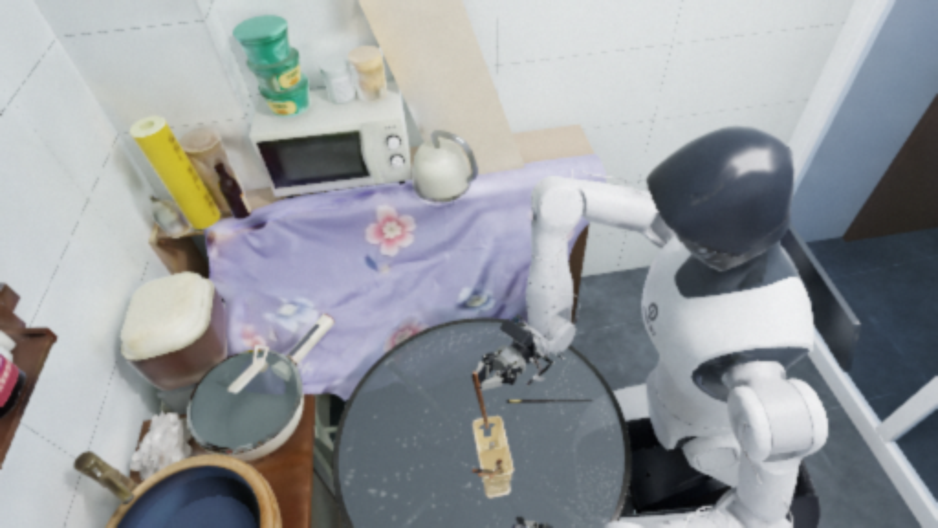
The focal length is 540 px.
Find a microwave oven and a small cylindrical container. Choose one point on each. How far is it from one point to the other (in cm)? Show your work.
Microwave oven: pixel (345, 153), depth ≈ 170.2 cm
Small cylindrical container: pixel (367, 65), depth ≈ 159.9 cm
Offset across the image ≈ 25.3 cm
Depth offset = 170.2 - 159.9 = 10.3 cm
Distance = sqrt(offset across the image^2 + depth offset^2) = sqrt(25.3^2 + 10.3^2) = 27.3 cm
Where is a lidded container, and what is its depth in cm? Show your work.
Position in the image: (167, 341)
Edges: (174, 275), (174, 388)
Span in pixels = 388 - 275 = 113 px
Physical span ≈ 31.7 cm
Distance from the camera = focal length * physical span / span in pixels = 540 * 31.7 / 113 = 151.5 cm
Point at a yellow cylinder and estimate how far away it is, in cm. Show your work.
Position in the image: (160, 147)
Edges: (142, 119), (212, 225)
Span in pixels = sqrt((212 - 142)^2 + (225 - 119)^2) = 127 px
Physical span ≈ 37.3 cm
Distance from the camera = focal length * physical span / span in pixels = 540 * 37.3 / 127 = 158.6 cm
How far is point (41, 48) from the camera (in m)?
1.364
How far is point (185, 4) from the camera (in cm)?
142.2
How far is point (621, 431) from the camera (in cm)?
147.0
